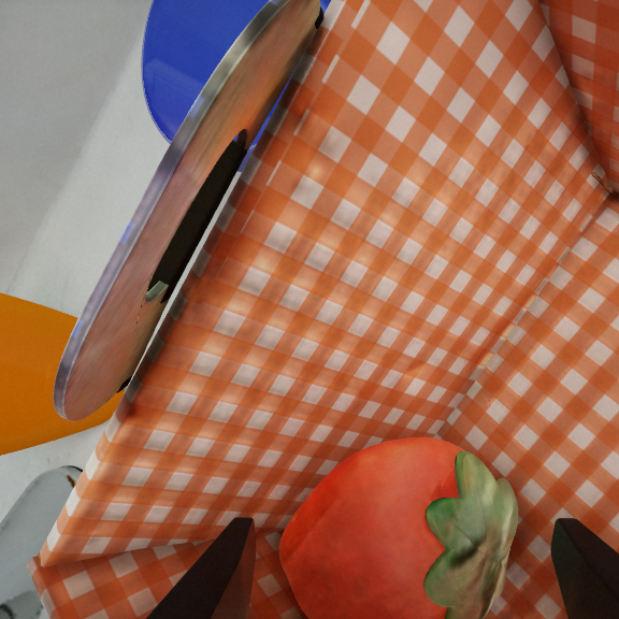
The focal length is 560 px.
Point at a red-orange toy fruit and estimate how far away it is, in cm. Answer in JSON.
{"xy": [364, 516], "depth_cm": 12.3}
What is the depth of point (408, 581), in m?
0.12
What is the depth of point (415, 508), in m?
0.12
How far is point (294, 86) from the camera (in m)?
0.10
